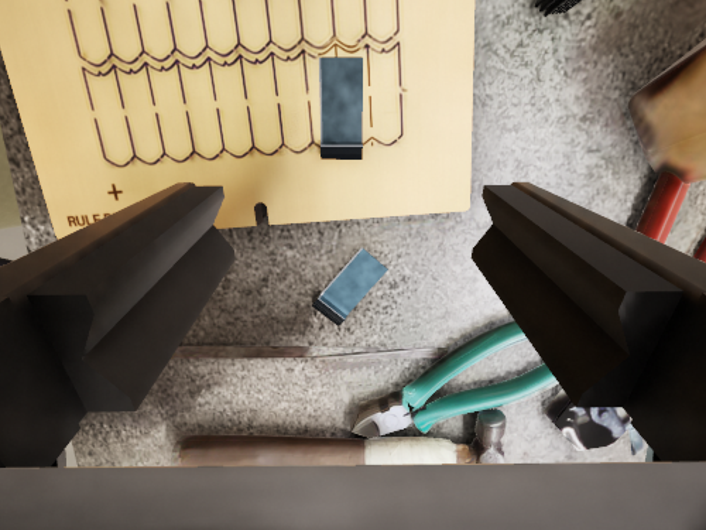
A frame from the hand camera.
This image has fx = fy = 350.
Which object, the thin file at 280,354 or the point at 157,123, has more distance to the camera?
thin file at 280,354
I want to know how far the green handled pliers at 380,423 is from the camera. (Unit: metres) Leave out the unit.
0.252
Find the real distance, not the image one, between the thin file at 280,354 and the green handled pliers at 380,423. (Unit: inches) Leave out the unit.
3.5
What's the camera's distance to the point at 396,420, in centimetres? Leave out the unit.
25.2
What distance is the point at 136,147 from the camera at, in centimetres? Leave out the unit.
19.7
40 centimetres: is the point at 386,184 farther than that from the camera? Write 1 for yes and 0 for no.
0
